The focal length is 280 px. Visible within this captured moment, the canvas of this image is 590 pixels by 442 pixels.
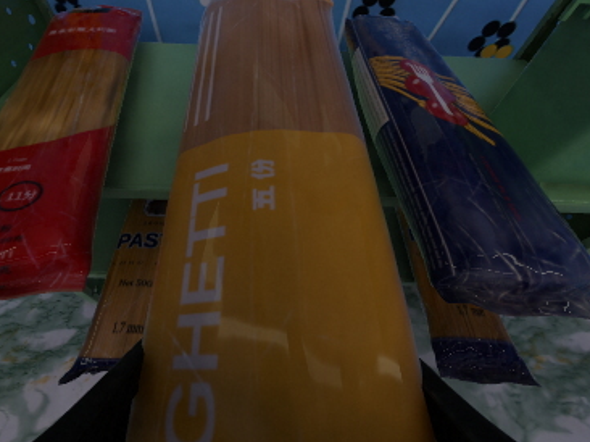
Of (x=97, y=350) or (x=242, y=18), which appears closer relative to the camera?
(x=242, y=18)

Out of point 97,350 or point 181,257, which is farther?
point 97,350

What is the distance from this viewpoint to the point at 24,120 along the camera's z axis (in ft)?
0.493

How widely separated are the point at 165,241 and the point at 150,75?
0.213m

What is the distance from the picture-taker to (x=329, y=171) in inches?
3.80

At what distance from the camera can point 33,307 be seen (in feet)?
1.193

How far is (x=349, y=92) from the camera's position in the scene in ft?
0.409

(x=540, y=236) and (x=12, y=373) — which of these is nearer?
(x=540, y=236)

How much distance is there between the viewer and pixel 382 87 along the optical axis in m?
0.199

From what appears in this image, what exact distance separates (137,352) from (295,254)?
0.055 meters

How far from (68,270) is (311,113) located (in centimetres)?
12.8

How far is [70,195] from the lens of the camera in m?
0.127

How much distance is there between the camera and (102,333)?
22.8cm

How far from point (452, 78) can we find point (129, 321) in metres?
0.320

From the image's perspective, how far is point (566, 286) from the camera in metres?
0.135

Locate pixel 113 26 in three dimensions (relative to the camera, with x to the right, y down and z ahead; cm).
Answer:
(-16.1, -17.2, 21.5)

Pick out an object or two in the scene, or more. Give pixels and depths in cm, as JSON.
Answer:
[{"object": "yellow pasta bag", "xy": [324, 323], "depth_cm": 7.4}, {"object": "blue pasta bag", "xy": [515, 234], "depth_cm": 13.8}, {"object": "red pasta bag", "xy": [52, 173], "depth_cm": 13.0}]

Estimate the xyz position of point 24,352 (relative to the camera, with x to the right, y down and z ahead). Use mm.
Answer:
(-344, 164, 338)
